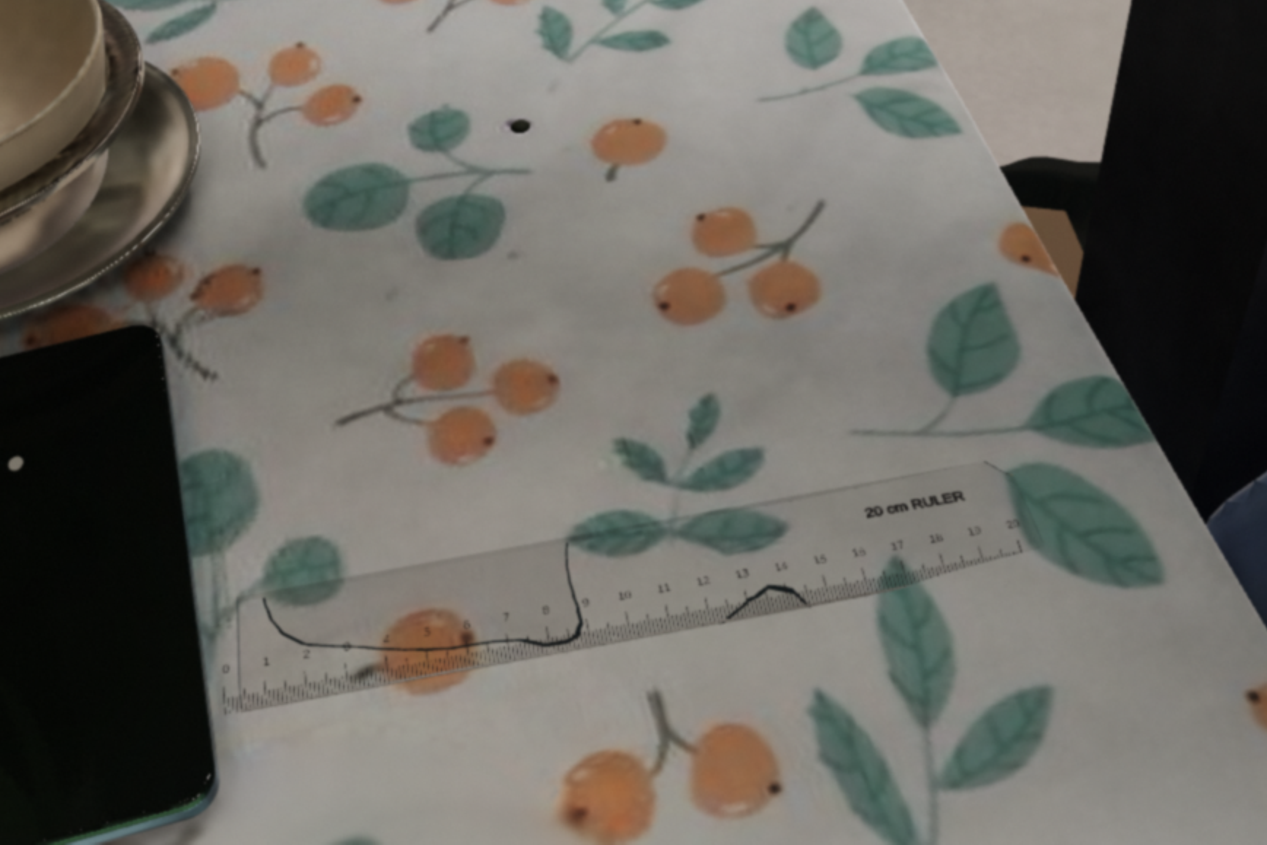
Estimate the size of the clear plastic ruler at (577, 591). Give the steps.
Actual size ~ 20.2 cm
Opposite edges: (238, 655), (1029, 508)
Size in the image = sqrt((1029 - 238)**2 + (655 - 508)**2) = 805 px
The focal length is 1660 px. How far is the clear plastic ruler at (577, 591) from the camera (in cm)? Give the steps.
Distance = focal length * actual size / size in the image = 1660 * 20.2 / 805 = 41.7 cm
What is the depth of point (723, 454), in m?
0.445
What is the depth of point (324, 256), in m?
0.513
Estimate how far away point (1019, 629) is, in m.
0.400
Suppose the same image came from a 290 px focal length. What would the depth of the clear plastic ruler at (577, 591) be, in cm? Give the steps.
Distance = focal length * actual size / size in the image = 290 * 20.2 / 805 = 7.3 cm
